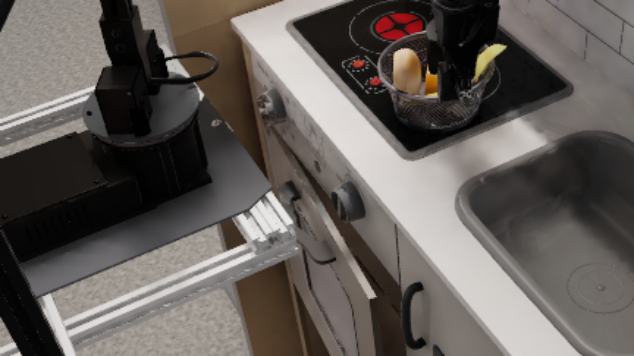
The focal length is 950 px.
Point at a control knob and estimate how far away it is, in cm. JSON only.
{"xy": [272, 109], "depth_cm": 103.2}
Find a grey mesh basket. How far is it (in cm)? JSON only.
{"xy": [463, 115], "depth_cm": 90.7}
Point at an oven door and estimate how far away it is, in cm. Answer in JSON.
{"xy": [329, 268], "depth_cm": 105.3}
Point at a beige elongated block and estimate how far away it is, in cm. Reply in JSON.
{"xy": [410, 82], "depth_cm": 84.9}
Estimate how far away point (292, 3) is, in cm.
108.1
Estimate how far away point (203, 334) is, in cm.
162.7
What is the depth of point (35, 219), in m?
0.785
